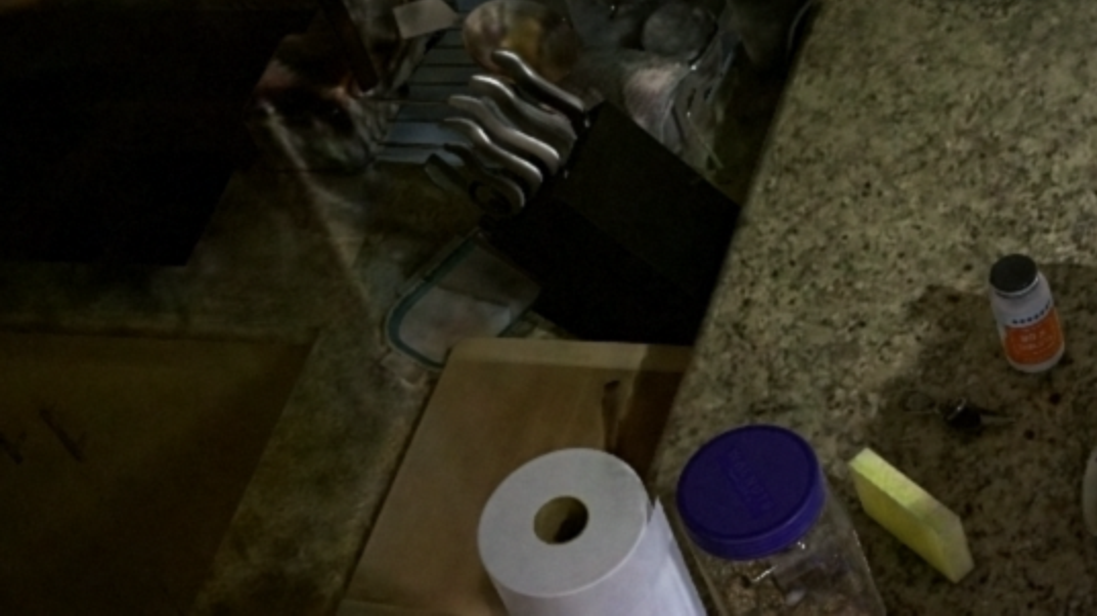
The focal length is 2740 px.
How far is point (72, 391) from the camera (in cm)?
303.0
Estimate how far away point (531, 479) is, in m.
2.015
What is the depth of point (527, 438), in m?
2.555
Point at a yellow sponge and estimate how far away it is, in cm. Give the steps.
Pixel: (881, 492)
Endpoints: (847, 463), (974, 563)
Apparent span = sqrt((974 - 847)^2 + (563 - 463)^2) = 162 px
Actual span: about 13.1 cm
Depth = focal length * actual span / apparent span = 2740 * 13.1 / 162 = 221.6 cm
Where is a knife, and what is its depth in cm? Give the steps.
Pixel: (563, 99)
Endpoints: (493, 49), (589, 125)
Apparent span = sqrt((589 - 493)^2 + (125 - 49)^2) = 122 px
Actual span: about 11.5 cm
Depth = focal length * actual span / apparent span = 2740 * 11.5 / 122 = 258.3 cm
